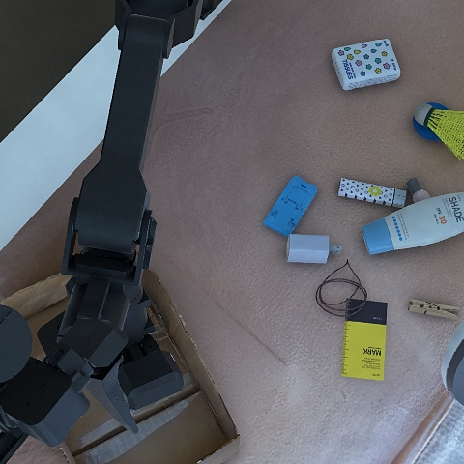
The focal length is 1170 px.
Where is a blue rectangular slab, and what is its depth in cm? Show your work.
Location: (296, 203)
Edges: (278, 198), (303, 214)
Size in pixels = sqrt((303 - 278)**2 + (214 - 198)**2) = 30 px
Actual size ~ 3.7 cm
Depth = focal length * actual size / size in pixels = 1170 * 3.7 / 30 = 144.3 cm
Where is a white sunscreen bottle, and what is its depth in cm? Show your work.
Location: (437, 221)
Edges: (429, 198), (442, 239)
Size in pixels = sqrt((442 - 429)**2 + (239 - 198)**2) = 43 px
Actual size ~ 5.5 cm
Depth = focal length * actual size / size in pixels = 1170 * 5.5 / 43 = 149.7 cm
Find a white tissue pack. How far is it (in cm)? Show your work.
Location: (371, 67)
Edges: (336, 70), (395, 57)
Size in pixels = sqrt((395 - 336)**2 + (70 - 57)**2) = 60 px
Actual size ~ 7.9 cm
Depth = focal length * actual size / size in pixels = 1170 * 7.9 / 60 = 154.1 cm
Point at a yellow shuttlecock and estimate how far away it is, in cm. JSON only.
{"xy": [426, 116], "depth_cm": 147.8}
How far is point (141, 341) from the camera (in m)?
1.234
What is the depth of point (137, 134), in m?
1.122
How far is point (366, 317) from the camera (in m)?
1.394
